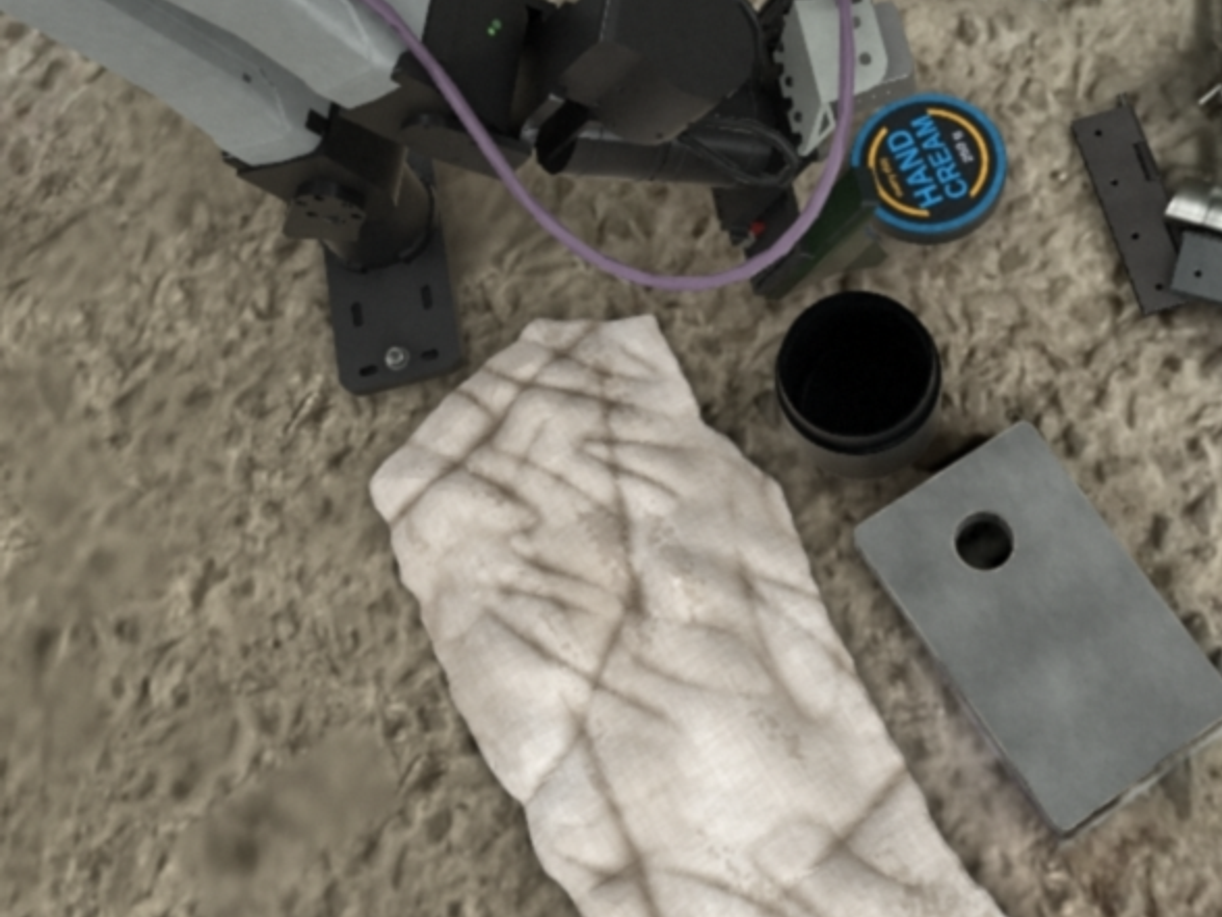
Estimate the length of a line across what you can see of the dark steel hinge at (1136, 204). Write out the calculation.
Physical span ≈ 3.7 cm
Edge pixels: (1105, 217), (1167, 193)
Span in the image = sqrt((1167 - 1105)^2 + (217 - 193)^2) = 66 px
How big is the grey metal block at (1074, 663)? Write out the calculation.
Physical span ≈ 17.3 cm
Edge pixels: (939, 474), (1151, 771)
Span in the image = sqrt((1151 - 939)^2 + (771 - 474)^2) = 365 px
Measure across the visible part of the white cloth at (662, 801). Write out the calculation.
Physical span ≈ 17.4 cm
Edge pixels: (546, 871), (862, 684)
Span in the image = sqrt((862 - 546)^2 + (871 - 684)^2) = 367 px
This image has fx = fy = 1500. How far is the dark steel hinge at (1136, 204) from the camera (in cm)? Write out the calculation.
Distance = focal length * physical span / span in the image = 1500 * 3.7 / 66 = 84.1 cm
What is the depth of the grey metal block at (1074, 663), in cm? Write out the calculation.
Distance = focal length * physical span / span in the image = 1500 * 17.3 / 365 = 71.1 cm
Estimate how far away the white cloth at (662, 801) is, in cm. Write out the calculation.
Distance = focal length * physical span / span in the image = 1500 * 17.4 / 367 = 71.1 cm
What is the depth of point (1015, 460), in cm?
76.6
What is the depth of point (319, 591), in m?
0.797
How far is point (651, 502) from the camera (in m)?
0.775
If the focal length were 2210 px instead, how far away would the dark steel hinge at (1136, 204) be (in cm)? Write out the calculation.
Distance = focal length * physical span / span in the image = 2210 * 3.7 / 66 = 123.9 cm
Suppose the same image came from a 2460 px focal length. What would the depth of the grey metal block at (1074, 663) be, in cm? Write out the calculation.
Distance = focal length * physical span / span in the image = 2460 * 17.3 / 365 = 116.6 cm
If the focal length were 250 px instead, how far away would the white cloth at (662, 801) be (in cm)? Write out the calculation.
Distance = focal length * physical span / span in the image = 250 * 17.4 / 367 = 11.9 cm
